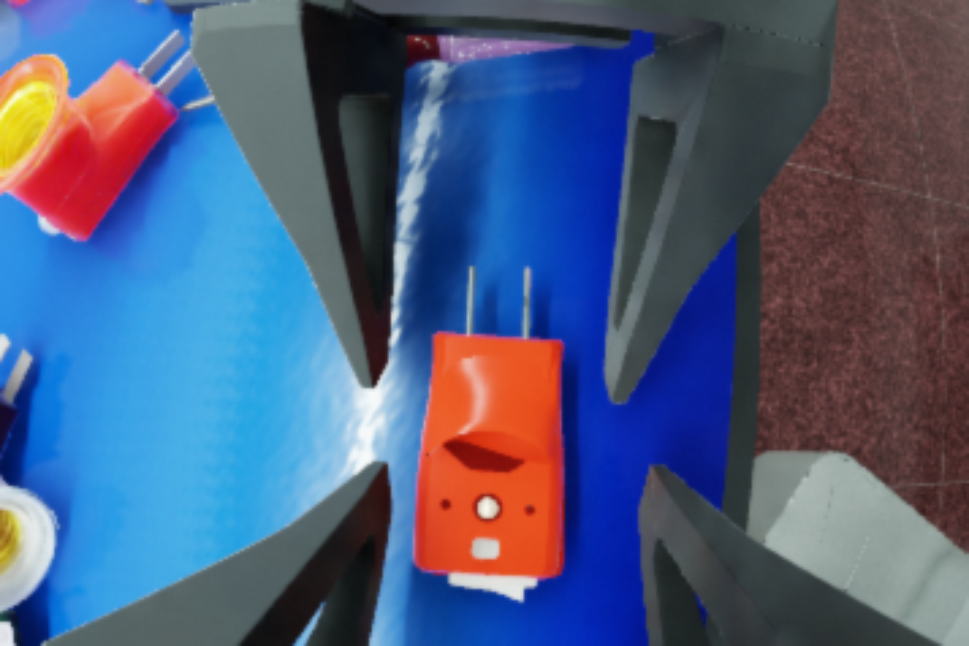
**distance from camera to the red plug cover located at (498, 419) in centimetres? Tell me briefly.**
Maybe 10.8cm.

**I'm wondering whether the red plug cover located at (498, 419) is less wide than 1.8cm.**
No.

